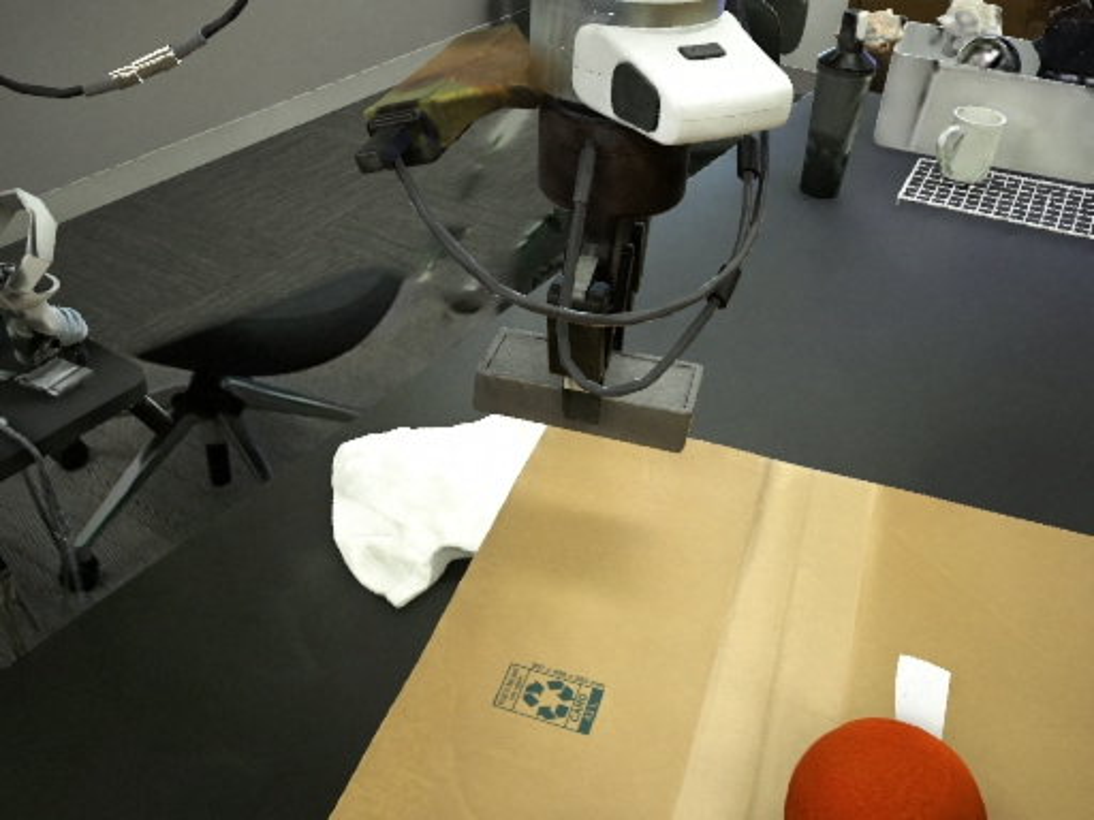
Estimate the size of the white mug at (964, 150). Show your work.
True span ≈ 12.7 cm
Opposite edges: (955, 180), (979, 107)
Span in pixels = √((979 - 955)² + (180 - 107)²) = 77 px
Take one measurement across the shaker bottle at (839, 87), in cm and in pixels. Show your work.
True span ≈ 28.1 cm
Opposite edges: (807, 194), (863, 10)
Span in pixels = √((863 - 807)² + (194 - 10)²) = 192 px
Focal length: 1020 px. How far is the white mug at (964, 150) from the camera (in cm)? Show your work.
Depth = focal length × true span / span in pixels = 1020 × 12.7 / 77 = 168.2 cm
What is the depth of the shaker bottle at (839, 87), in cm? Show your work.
Depth = focal length × true span / span in pixels = 1020 × 28.1 / 192 = 149.3 cm
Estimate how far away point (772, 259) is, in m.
1.451
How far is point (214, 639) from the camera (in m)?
0.862
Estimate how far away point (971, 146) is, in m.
1.619
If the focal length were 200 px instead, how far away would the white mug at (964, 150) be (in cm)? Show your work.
Depth = focal length × true span / span in pixels = 200 × 12.7 / 77 = 33.0 cm
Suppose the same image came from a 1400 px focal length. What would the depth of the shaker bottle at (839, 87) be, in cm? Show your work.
Depth = focal length × true span / span in pixels = 1400 × 28.1 / 192 = 204.9 cm
